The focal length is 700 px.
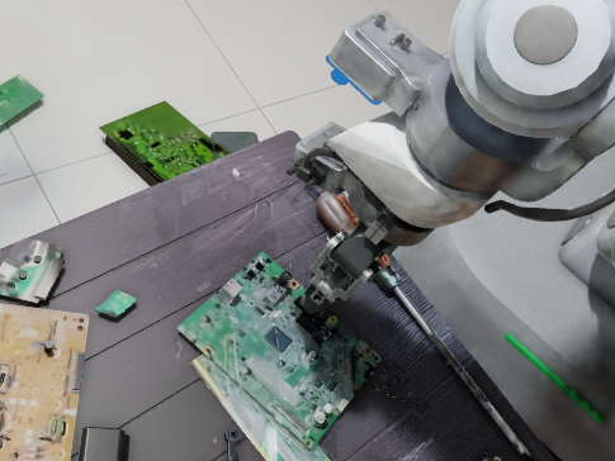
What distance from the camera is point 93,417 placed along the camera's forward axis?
53.6cm

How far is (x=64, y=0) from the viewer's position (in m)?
1.242

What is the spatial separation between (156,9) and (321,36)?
13.25 inches

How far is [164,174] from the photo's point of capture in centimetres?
106.8

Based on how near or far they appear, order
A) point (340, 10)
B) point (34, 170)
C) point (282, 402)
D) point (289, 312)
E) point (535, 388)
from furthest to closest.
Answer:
point (340, 10) > point (34, 170) > point (535, 388) > point (289, 312) > point (282, 402)

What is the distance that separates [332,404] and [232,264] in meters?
0.156

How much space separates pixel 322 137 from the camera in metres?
0.492

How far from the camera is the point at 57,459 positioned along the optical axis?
510mm

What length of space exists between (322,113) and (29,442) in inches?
36.53

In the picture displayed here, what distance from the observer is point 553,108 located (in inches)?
13.06

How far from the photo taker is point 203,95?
1.243m

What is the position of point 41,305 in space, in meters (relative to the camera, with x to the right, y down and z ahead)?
(-0.217, 0.061, 0.565)

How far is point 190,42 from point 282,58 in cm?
18.0

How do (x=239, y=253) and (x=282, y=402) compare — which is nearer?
(x=282, y=402)

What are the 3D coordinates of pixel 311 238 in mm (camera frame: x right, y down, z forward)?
(4, 8, 696)

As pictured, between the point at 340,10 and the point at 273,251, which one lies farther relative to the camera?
the point at 340,10

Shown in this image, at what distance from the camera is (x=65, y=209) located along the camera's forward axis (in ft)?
3.395
